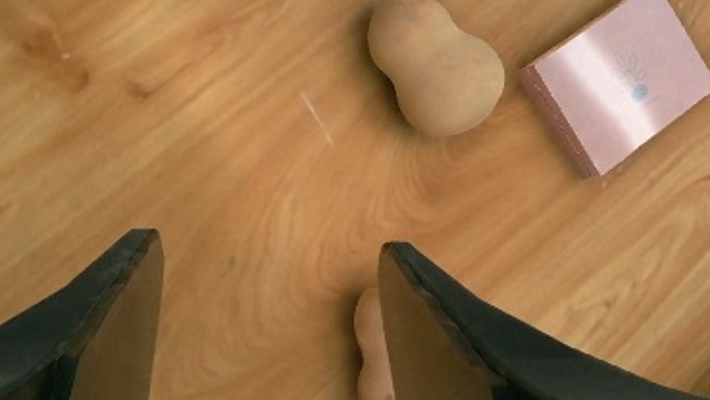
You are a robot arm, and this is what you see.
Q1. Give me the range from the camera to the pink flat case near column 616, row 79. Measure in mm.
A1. 305 mm.

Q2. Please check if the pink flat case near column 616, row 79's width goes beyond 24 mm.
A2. Yes.

